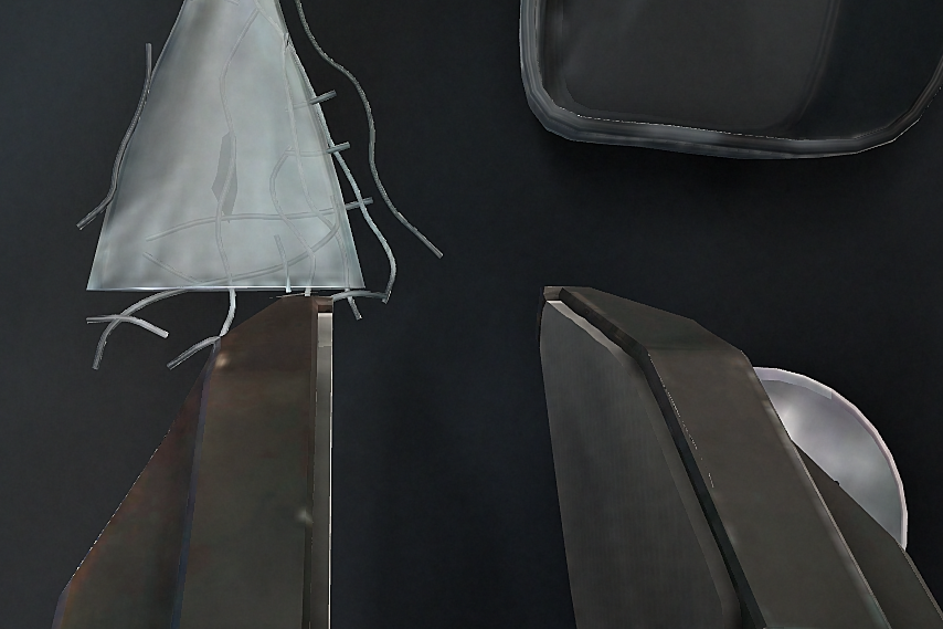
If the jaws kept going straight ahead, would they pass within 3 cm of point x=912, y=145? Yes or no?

no

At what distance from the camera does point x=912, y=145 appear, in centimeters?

15.4

